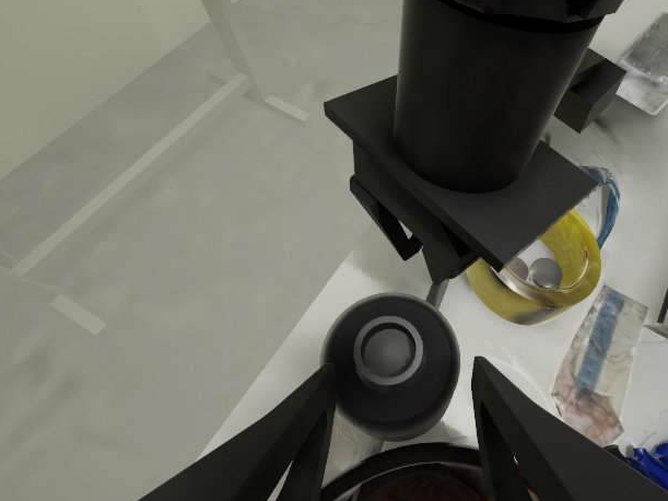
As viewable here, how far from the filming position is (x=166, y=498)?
0.057 meters

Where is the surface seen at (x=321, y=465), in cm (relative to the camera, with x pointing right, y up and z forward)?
(0.0, -6.5, 9.4)

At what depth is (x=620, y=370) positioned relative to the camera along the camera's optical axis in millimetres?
187

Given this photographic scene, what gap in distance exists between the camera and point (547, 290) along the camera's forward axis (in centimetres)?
18.7

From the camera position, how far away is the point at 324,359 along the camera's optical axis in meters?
0.137

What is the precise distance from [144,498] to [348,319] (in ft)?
0.298

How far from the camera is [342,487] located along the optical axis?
11.6 cm

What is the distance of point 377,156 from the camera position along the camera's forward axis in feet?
0.441

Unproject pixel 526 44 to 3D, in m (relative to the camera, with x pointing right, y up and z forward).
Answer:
(0.049, 0.050, 0.075)

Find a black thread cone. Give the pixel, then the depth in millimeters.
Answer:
(394, 398), 120 millimeters

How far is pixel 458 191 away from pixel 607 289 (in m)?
0.217

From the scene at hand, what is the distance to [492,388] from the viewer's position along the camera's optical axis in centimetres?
7.4

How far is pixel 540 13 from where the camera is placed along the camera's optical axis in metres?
0.067
